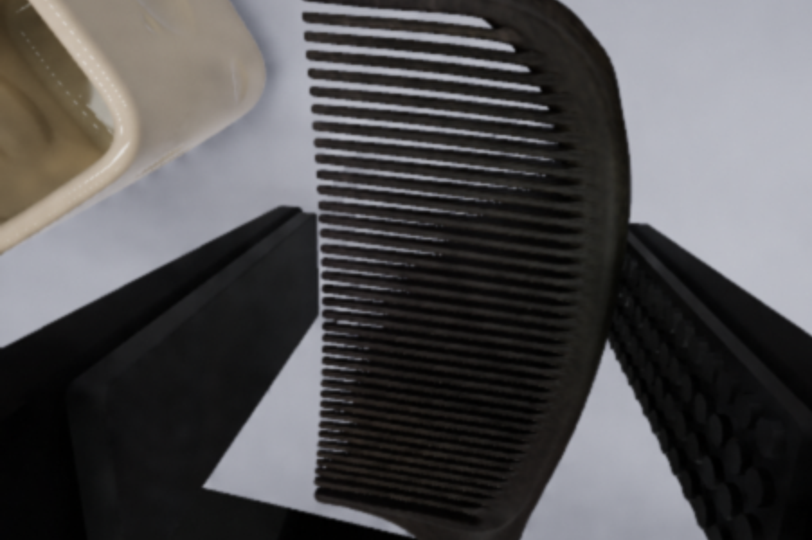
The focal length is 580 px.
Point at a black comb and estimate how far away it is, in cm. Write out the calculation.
Pixel: (465, 454)
Edges: (322, 338), (610, 330)
Size in the image = sqrt((610 - 322)^2 + (338 - 330)^2) = 288 px
Actual size: about 5.2 cm
Distance = focal length * actual size / size in the image = 580 * 5.2 / 288 = 10.5 cm
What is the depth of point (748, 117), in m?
0.242
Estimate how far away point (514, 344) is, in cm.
10.1
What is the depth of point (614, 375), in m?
0.290
